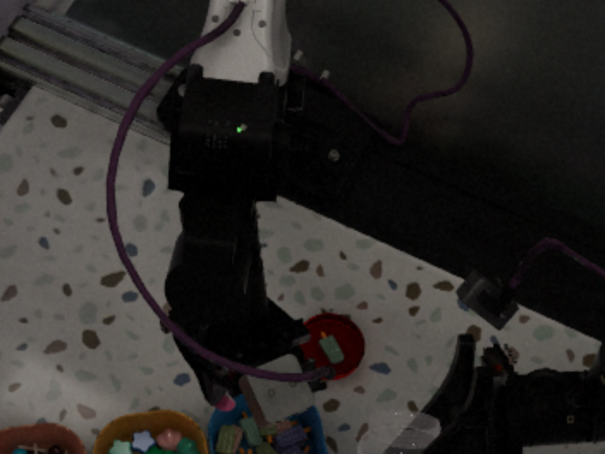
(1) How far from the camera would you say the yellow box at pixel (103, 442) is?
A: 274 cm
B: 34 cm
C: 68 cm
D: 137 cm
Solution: D
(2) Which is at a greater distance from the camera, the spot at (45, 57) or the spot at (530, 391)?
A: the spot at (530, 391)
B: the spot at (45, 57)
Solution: B
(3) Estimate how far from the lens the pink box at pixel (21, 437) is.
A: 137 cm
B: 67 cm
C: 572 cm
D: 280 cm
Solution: A
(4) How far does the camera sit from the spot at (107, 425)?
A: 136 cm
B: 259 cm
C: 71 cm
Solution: A
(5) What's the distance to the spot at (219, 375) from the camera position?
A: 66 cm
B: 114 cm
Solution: B
